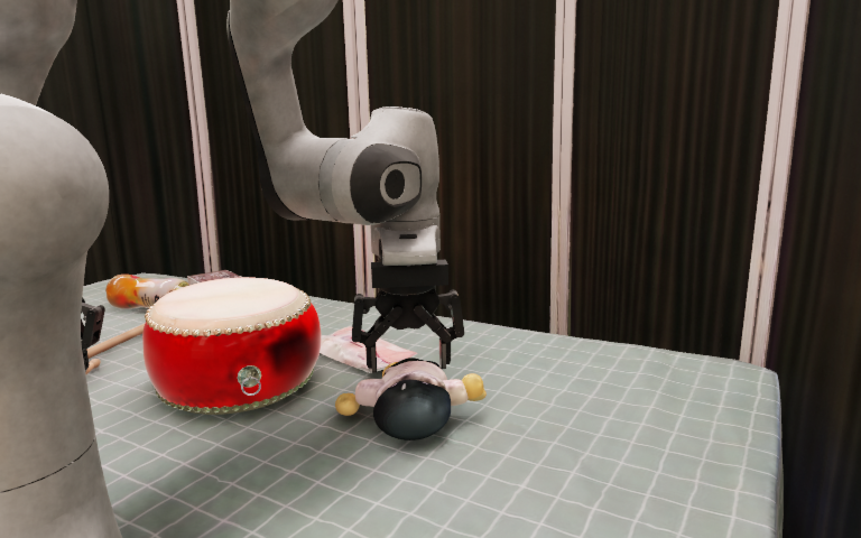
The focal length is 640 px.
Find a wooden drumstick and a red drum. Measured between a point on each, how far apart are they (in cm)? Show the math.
Wooden drumstick: at (126, 335), depth: about 110.4 cm
Red drum: at (193, 359), depth: about 79.4 cm
Difference across the image: about 23.1 cm
Depth difference = 110.4 - 79.4 = 31.0 cm
Total distance = sqrt(difference across the image^2 + depth difference^2) = sqrt(23.1^2 + 31.0^2) = 38.7 cm
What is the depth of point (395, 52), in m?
1.453
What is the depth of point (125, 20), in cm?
156.3
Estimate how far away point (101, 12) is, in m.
1.572
